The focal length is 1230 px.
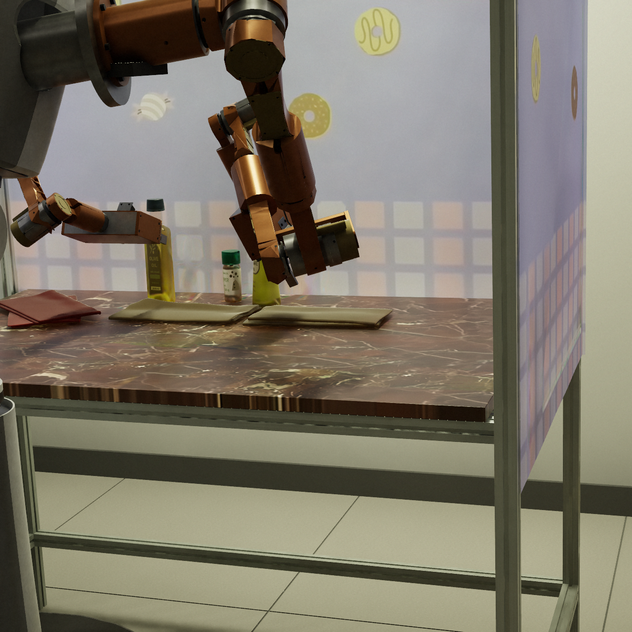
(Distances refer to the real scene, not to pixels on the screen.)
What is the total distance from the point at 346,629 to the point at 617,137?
4.454 feet

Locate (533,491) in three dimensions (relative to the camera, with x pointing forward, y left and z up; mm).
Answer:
(3277, -578, -466)

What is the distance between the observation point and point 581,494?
323.7 cm

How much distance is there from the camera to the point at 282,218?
6.883 ft

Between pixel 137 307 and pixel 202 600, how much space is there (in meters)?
0.833

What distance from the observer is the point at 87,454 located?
3.685 meters

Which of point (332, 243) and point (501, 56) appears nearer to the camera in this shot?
point (501, 56)

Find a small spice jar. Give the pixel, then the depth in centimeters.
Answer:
(232, 296), 237.6 centimeters

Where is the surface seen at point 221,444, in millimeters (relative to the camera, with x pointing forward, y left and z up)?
(3550, 271, -371)

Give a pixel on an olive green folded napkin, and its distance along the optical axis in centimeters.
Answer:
(144,306), 233.0 centimeters

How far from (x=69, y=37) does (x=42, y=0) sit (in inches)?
2.94

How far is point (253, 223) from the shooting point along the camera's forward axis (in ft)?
6.123

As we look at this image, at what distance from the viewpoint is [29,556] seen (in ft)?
5.678

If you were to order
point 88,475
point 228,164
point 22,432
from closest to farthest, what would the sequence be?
1. point 228,164
2. point 22,432
3. point 88,475

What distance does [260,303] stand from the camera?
2.309 m

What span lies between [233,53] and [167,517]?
206.8 cm

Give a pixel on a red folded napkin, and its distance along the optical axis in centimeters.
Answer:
(37, 305), 235.8 centimeters

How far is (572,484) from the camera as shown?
7.721 ft

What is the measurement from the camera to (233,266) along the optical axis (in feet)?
7.762

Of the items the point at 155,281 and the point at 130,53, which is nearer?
the point at 130,53
